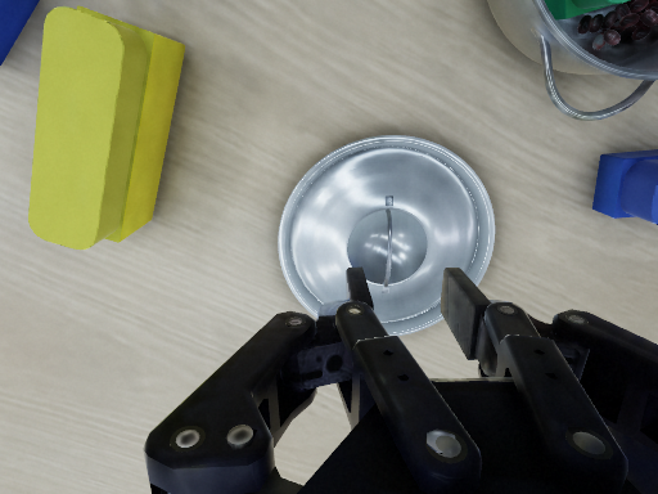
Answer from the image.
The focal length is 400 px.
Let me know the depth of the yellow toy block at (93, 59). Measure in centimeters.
about 14.3 centimeters
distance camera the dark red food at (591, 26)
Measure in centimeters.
about 18.7 centimeters
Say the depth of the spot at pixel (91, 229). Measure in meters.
about 0.166 meters
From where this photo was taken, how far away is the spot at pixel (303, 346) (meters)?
about 0.112 meters
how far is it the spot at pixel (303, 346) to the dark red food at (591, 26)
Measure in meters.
about 0.202 meters
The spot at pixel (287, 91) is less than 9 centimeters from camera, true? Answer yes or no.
no
